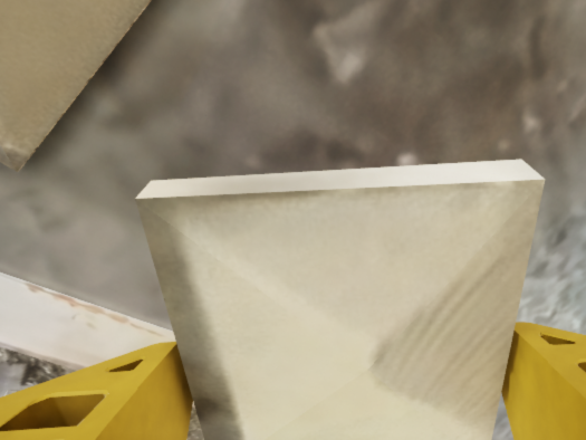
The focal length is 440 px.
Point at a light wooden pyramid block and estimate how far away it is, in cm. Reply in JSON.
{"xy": [426, 294], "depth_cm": 7.6}
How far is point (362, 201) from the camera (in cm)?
7.0
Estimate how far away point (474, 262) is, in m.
0.07
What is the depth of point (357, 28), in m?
0.12
